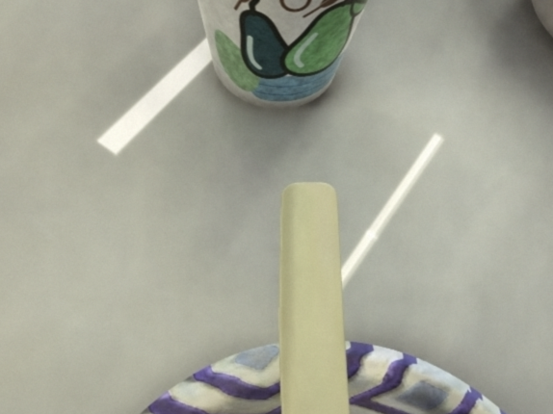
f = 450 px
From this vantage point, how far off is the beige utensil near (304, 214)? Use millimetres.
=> About 92 mm
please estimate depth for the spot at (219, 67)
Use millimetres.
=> About 202 mm
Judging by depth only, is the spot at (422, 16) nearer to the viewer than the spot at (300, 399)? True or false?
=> False
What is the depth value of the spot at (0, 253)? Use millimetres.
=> About 171 mm
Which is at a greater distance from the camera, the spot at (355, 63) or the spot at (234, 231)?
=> The spot at (355, 63)
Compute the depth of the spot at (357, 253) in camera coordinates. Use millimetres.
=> About 180 mm
